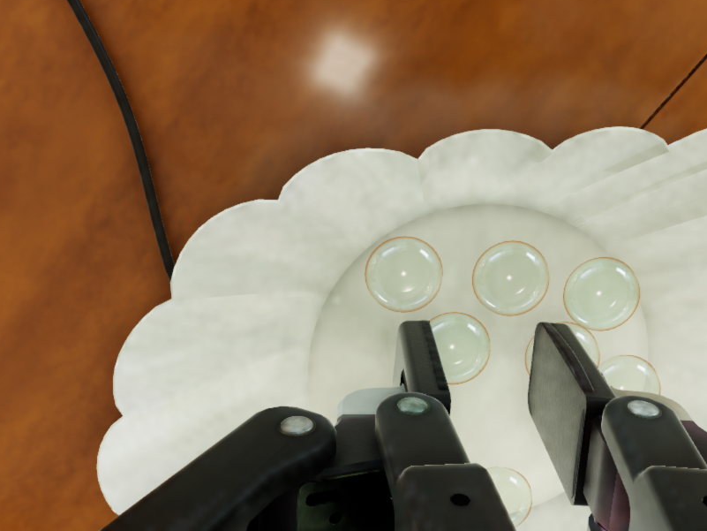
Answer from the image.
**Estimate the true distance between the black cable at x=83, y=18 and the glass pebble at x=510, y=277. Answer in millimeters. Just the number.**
106

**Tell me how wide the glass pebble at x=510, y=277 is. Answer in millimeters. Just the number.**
17

